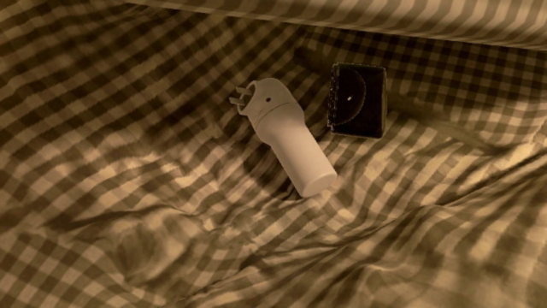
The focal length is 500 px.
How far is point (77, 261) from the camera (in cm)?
31.5
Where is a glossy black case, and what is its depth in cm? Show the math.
Location: (360, 113)
Edges: (329, 97), (386, 103)
Apparent size = √((386 - 329)² + (103 - 97)²) = 57 px
True size ≈ 5.0 cm
Distance from the camera = focal length · true size / apparent size = 500 · 5.0 / 57 = 43.9 cm
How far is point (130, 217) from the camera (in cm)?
34.8
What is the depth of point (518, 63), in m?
0.47
